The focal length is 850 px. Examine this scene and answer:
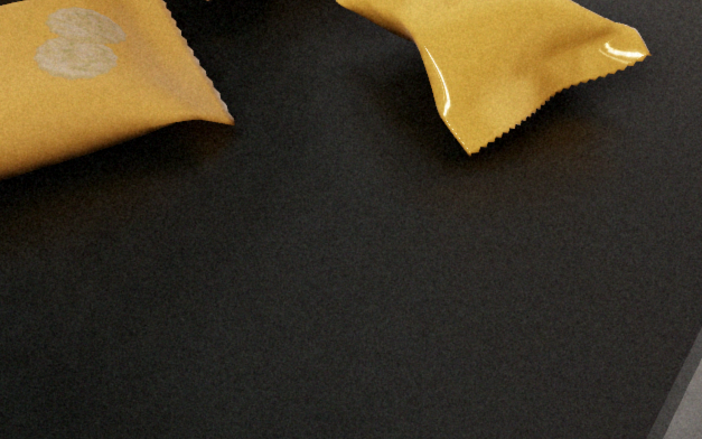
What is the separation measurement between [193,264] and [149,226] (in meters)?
0.02

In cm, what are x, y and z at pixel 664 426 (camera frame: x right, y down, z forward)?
(6.3, 4.2, 17.2)

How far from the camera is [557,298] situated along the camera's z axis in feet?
0.58

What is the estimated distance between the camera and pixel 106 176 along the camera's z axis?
22.3cm

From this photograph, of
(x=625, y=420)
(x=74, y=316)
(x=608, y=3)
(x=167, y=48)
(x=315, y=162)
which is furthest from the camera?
(x=608, y=3)

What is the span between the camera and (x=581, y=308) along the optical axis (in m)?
0.17

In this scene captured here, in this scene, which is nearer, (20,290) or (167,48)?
(20,290)

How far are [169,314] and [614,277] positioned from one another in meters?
0.10

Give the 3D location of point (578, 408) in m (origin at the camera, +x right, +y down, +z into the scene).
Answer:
(0.042, 0.035, 0.156)

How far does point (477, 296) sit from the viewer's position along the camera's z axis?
0.18 m

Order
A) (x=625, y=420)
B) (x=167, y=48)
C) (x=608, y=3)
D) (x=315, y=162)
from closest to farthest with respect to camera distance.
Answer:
1. (x=625, y=420)
2. (x=315, y=162)
3. (x=167, y=48)
4. (x=608, y=3)

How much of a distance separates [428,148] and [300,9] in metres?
0.09

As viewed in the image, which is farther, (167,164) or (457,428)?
(167,164)

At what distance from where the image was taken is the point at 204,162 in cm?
22.4

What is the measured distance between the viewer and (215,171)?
0.724 ft

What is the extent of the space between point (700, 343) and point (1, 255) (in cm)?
15.9

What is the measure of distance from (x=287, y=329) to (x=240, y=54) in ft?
0.40

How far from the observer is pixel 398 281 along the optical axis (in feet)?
0.61

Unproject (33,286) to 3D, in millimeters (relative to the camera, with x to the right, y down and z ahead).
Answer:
(-72, 15, 192)

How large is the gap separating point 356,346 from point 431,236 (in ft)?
0.12

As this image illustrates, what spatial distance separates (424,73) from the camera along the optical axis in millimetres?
251

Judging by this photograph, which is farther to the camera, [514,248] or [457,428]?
[514,248]

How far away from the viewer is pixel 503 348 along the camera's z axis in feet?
0.55
